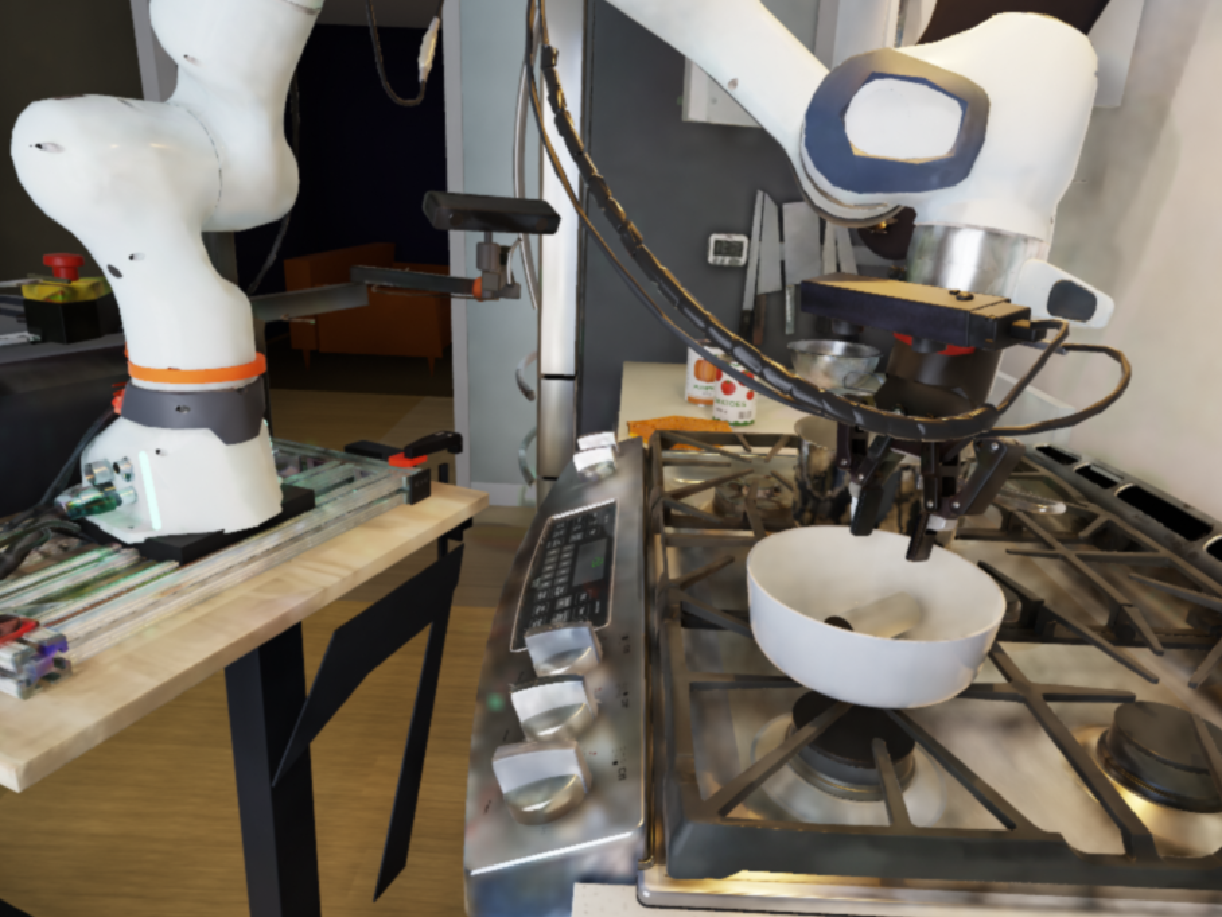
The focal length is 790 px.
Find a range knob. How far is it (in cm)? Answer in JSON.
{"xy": [547, 700], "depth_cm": 53.8}
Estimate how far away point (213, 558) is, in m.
0.749
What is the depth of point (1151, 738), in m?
0.565
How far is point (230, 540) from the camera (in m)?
0.782
